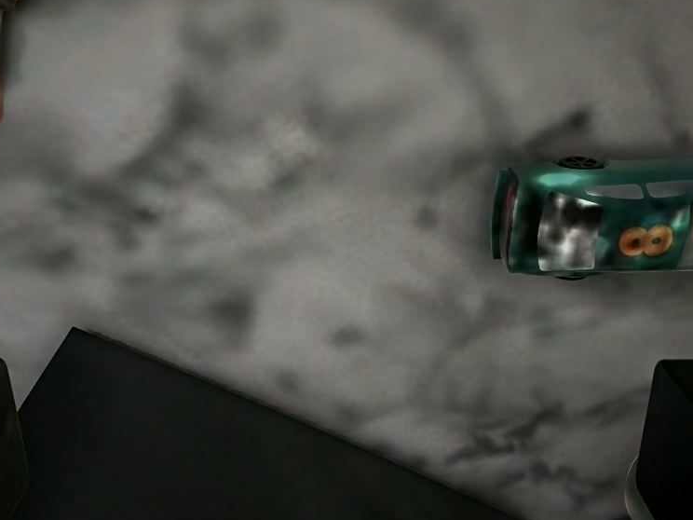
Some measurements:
Depth order question: does the small green toy car at x=544, y=205 come after the surface at x=383, y=390 going away from the camera?
No

I want to know how far the surface at x=57, y=280 is from the camera. Reply in plain English.
The picture puts the surface at x=57, y=280 at a depth of 6.9 in.

Tell me how far into the scene the surface at x=245, y=514 sits, measured from the camera. Reply in plain English.
The surface at x=245, y=514 lies at roughly 6.3 in from the camera.

How far is the surface at x=183, y=486 from where the picture was taken? Reply in plain English.
The z-distance from the camera to the surface at x=183, y=486 is 6.2 in.

Estimate the distance that separates the surface at x=77, y=233 and the small green toy car at x=544, y=205. Reply in plain English.
The distance from the surface at x=77, y=233 to the small green toy car at x=544, y=205 is 4.2 in.

does the surface at x=77, y=233 exceed 3 in in distance from the camera
Yes

Depth reading at the surface at x=10, y=219? Reply in plain English.
The range from the camera to the surface at x=10, y=219 is 6.6 in.

Give an estimate of the distance between the surface at x=383, y=390 and the surface at x=57, y=280. Reply in plain English.
The straight-line distance between the surface at x=383, y=390 and the surface at x=57, y=280 is 3.5 in.

